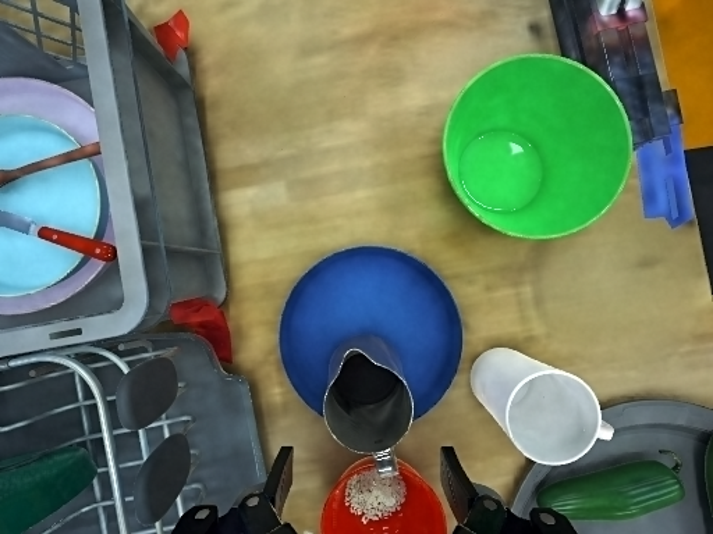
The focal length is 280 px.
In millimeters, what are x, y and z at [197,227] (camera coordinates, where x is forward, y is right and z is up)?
(287, -165, 41)

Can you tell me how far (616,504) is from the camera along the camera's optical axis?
254 millimetres

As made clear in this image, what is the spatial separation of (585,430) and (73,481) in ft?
1.275

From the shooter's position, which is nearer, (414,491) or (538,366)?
(538,366)

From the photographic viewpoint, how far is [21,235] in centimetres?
29.7

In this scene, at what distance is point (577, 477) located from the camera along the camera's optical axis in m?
0.277

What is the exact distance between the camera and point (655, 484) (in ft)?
0.840

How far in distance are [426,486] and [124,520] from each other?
222 millimetres

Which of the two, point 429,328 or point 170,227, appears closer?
point 170,227

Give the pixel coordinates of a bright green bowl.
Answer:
[543,175]

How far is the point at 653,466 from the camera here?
0.266 metres

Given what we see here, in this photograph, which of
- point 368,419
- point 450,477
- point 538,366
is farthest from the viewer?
point 368,419

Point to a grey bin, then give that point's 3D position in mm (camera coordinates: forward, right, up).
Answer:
[180, 207], at (263, -167, 56)

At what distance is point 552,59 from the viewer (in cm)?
23.4

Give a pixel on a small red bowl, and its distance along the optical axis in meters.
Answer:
[424, 506], 0.271 meters

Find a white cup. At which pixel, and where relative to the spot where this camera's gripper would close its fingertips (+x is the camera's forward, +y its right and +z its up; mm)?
(554, 415), offset (76, 171, -19)

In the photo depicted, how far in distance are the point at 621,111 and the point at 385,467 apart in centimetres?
34.8

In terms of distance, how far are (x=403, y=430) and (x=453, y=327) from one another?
4.56 inches

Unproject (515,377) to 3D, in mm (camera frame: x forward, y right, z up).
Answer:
(223, 128, -89)

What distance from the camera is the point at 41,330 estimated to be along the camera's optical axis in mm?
183

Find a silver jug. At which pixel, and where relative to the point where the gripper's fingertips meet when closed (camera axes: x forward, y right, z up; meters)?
[376,384], offset (0.120, 0.015, -0.010)

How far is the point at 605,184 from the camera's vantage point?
24.1 cm

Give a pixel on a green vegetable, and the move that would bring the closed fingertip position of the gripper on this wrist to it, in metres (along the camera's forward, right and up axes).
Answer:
(644, 477), offset (0.088, 0.264, -0.084)
